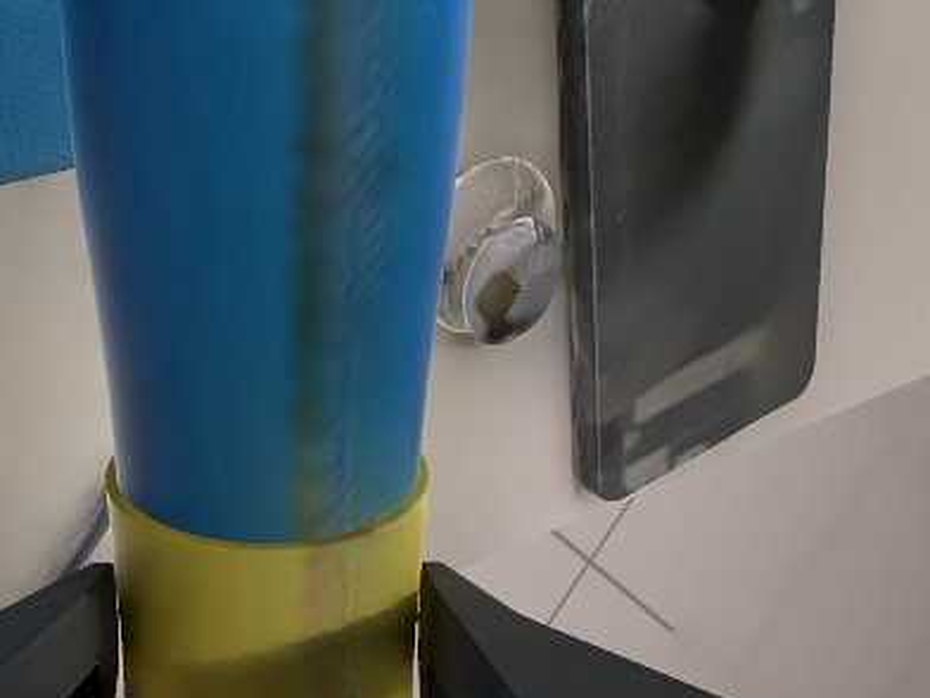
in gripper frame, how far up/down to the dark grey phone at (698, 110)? Up: 1.2 in.
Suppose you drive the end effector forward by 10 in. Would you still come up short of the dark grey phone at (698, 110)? No.
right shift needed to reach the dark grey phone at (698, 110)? Yes.
